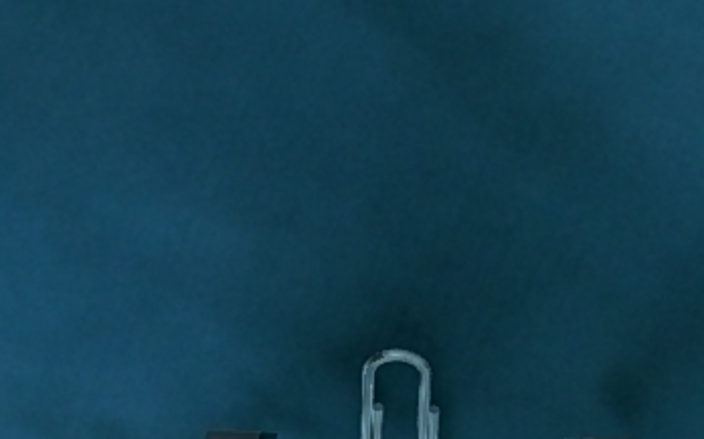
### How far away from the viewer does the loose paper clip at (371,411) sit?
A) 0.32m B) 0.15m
B)

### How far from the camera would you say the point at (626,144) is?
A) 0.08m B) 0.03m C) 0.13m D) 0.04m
C)

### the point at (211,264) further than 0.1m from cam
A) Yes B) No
A)

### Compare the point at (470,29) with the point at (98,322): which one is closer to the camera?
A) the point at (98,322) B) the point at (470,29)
B)

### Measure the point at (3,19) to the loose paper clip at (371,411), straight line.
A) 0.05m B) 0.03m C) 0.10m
A)

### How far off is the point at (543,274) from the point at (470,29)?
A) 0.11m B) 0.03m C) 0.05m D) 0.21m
B)

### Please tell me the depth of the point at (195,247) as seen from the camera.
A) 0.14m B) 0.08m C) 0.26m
A)

